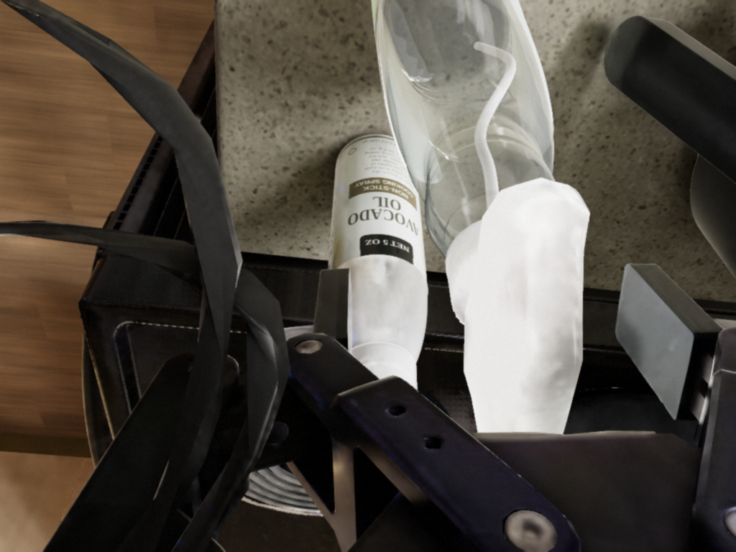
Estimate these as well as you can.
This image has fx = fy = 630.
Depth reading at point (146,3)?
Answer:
Approximately 119.2 cm
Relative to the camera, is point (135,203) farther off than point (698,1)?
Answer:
Yep
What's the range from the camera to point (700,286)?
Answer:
Approximately 49.1 cm
